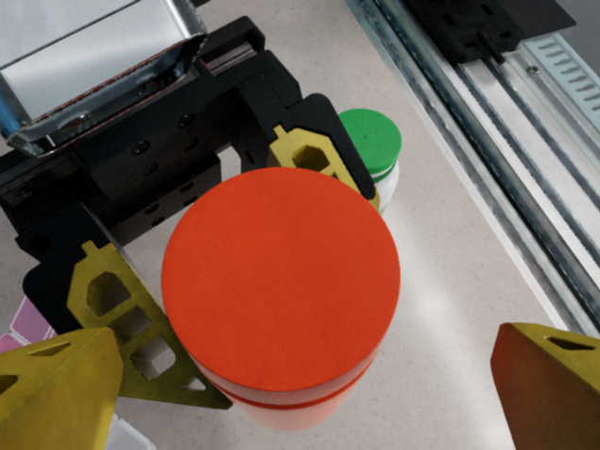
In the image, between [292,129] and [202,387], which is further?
[202,387]

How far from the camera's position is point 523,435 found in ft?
0.281

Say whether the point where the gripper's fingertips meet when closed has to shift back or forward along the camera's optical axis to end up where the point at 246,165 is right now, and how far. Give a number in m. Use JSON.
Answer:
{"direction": "forward", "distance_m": 0.082}

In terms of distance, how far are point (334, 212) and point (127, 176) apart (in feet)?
0.250

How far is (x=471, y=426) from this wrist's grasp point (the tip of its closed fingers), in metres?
0.226

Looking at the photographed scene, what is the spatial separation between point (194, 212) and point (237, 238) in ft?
0.039

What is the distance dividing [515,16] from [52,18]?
0.475 meters

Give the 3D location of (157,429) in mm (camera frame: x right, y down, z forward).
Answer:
(-84, 120, 265)

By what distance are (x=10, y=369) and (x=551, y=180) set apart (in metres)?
0.384

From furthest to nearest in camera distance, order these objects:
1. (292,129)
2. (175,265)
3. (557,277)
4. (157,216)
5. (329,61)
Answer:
(329,61) → (557,277) → (157,216) → (292,129) → (175,265)

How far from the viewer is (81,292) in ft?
0.403

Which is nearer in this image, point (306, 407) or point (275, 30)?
point (306, 407)

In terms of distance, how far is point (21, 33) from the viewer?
0.070 m

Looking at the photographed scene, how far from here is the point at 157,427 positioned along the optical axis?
0.871 feet

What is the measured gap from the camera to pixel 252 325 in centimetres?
9.0

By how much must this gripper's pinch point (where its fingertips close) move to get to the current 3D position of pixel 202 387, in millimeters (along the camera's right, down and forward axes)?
(-60, 73, 179)

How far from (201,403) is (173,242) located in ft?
0.200

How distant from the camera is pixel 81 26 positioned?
74 millimetres

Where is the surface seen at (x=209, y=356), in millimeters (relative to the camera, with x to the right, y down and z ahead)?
(-17, 25, 87)

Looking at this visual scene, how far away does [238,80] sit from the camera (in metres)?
0.142

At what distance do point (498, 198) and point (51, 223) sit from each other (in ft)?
1.118

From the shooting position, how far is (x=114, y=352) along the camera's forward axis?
3.71 inches

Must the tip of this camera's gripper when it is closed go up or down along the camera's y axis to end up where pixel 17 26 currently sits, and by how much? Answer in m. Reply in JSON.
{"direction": "up", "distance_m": 0.057}

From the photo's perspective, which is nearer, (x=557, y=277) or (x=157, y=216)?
(x=157, y=216)

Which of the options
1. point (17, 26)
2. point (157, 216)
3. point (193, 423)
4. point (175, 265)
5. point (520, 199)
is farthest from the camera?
point (520, 199)

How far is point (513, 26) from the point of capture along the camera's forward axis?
0.423 meters

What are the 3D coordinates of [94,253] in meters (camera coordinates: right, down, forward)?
(-0.057, 0.008, 0.124)
